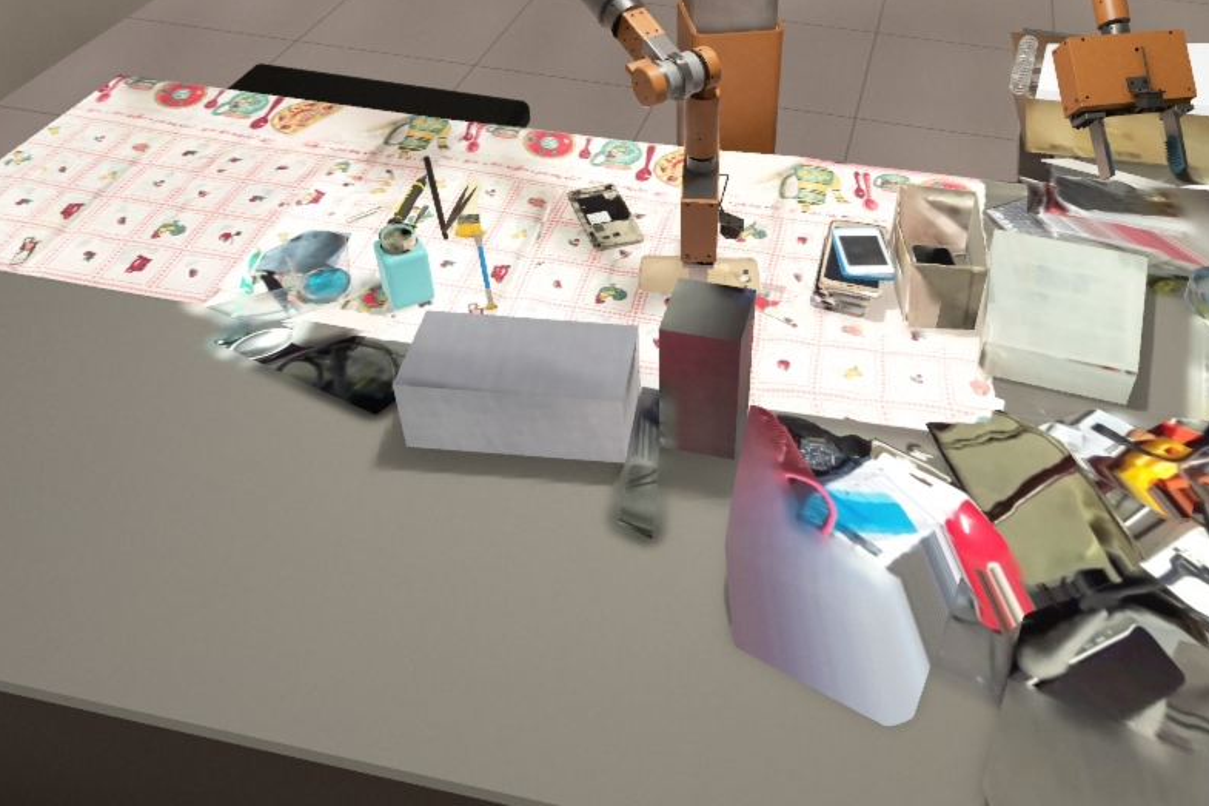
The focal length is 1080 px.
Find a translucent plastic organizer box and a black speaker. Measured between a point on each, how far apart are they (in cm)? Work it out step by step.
Translucent plastic organizer box: pixel (1068, 305), depth ≈ 131.9 cm
Black speaker: pixel (699, 339), depth ≈ 106.7 cm
Difference in the image plane ≈ 44.0 cm
Depth difference = 131.9 - 106.7 = 25.2 cm
Straight-line distance = √(difference in the image plane² + depth difference²) = √(44.0² + 25.2²) = 50.7 cm
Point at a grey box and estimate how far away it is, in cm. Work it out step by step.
Pixel: (484, 364)
Edges: (395, 377), (638, 394)
Apparent span = √((638 - 395)² + (394 - 377)²) = 244 px
Actual span ≈ 25.3 cm
Distance = focal length × actual span / apparent span = 1080 × 25.3 / 244 = 112.0 cm
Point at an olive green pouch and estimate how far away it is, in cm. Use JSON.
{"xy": [1012, 460], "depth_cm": 116.3}
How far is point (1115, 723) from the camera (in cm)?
93.4
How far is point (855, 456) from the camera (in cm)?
114.9
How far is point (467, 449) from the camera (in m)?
1.158
